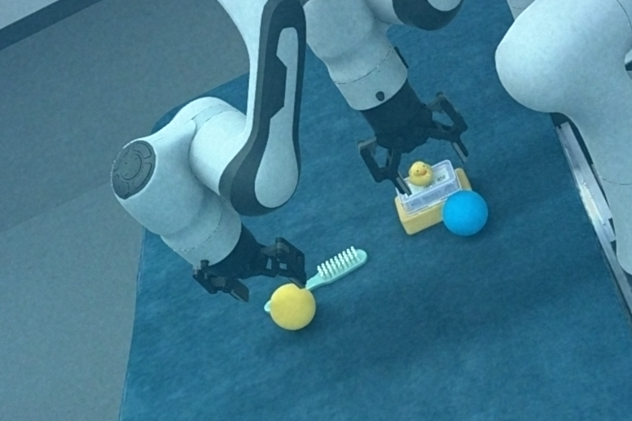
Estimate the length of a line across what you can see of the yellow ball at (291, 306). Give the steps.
True size ≈ 6.4 cm
Edges: (270, 300), (314, 314)
Apparent size = √((314 - 270)² + (314 - 300)²) = 46 px
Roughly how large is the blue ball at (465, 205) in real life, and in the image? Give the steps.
True size ≈ 6.3 cm
Edges: (465, 189), (465, 235)
Apparent size = 235 - 189 = 46 px
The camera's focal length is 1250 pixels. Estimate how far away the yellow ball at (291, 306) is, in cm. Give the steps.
Distance from the camera = focal length · true size / apparent size = 1250 · 6.4 / 46 = 173.9 cm
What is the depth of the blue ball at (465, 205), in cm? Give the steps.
Distance from the camera = focal length · true size / apparent size = 1250 · 6.3 / 46 = 171.2 cm
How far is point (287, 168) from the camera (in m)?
1.438
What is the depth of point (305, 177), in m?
2.075
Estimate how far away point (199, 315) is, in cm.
190.6
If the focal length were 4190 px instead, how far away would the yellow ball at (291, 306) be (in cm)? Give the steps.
Distance from the camera = focal length · true size / apparent size = 4190 · 6.4 / 46 = 583.0 cm
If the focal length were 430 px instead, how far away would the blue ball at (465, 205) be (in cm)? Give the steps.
Distance from the camera = focal length · true size / apparent size = 430 · 6.3 / 46 = 58.9 cm
